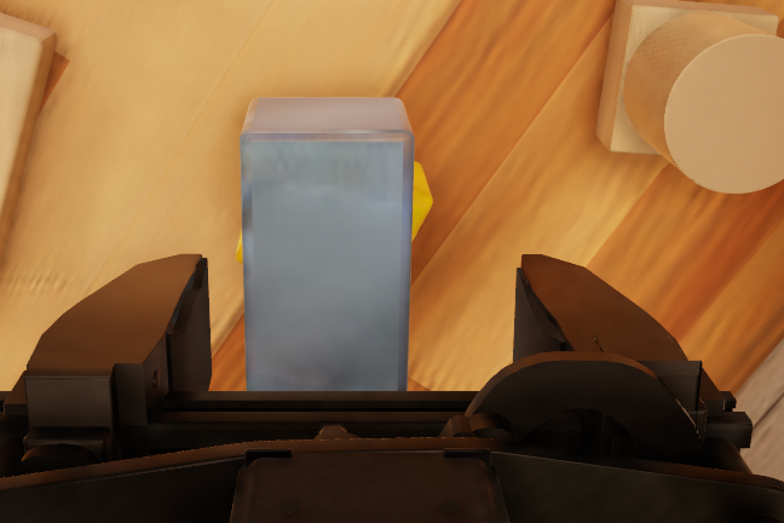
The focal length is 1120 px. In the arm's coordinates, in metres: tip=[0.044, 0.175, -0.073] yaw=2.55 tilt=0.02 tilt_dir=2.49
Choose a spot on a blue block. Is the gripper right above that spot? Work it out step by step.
Blue block: at (359, 208)
Spot straight below the gripper: (359, 295)
Error right in the picture ≈ 0.000 m
Error up in the picture ≈ 0.017 m
Picture right, in the arm's axes = (cos(yaw), sin(yaw)) = (cos(2.55), sin(2.55)) = (-0.830, 0.558)
Picture up, in the arm's axes = (-sin(yaw), cos(yaw)) = (-0.558, -0.830)
Move = error right * picture right + error up * picture up = 0.000 * (-0.830, 0.558) + 0.017 * (-0.558, -0.830) = (-0.009, -0.014) m
New position = tip + move = (0.044, 0.175) + (-0.009, -0.014) = (0.035, 0.161) m
Length of the move = sqrt((-0.009)^2 + (-0.014)^2) = 0.017 m
Lined up (within 0.02 m)? 0.017 < 0.02, so yes
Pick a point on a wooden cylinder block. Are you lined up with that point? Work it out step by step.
Wooden cylinder block: at (710, 81)
Spot straight below the gripper: (359, 295)
Error right in the picture ≈ 0.062 m
Error up in the picture ≈ 0.035 m
Picture right, in the arm's axes = (cos(yaw), sin(yaw)) = (cos(2.55), sin(2.55)) = (-0.830, 0.558)
Picture up, in the arm's axes = (-sin(yaw), cos(yaw)) = (-0.558, -0.830)
Move = error right * picture right + error up * picture up = 0.062 * (-0.830, 0.558) + 0.035 * (-0.558, -0.830) = (-0.071, 0.006) m
New position = tip + move = (0.044, 0.175) + (-0.071, 0.006) = (-0.027, 0.181) m
Length of the move = sqrt((-0.071)^2 + 0.006^2) = 0.071 m
Lined up (within 0.02 m)? 0.071 >= 0.02, so no
